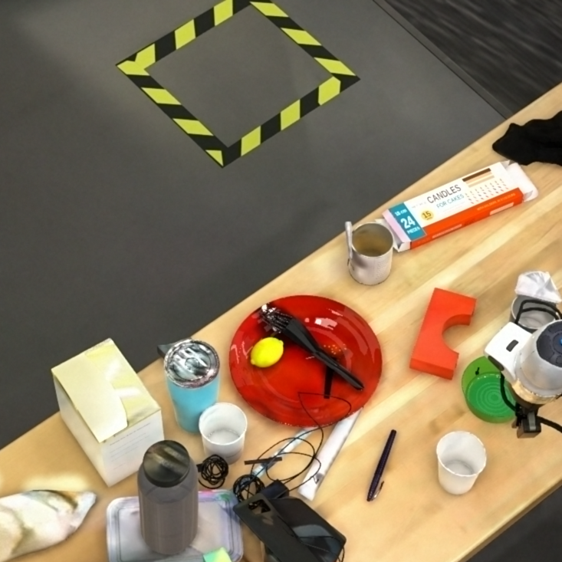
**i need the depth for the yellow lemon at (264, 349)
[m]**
2.66 m.

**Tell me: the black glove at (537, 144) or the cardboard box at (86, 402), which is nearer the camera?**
The cardboard box.

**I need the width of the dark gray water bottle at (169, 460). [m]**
0.09 m.

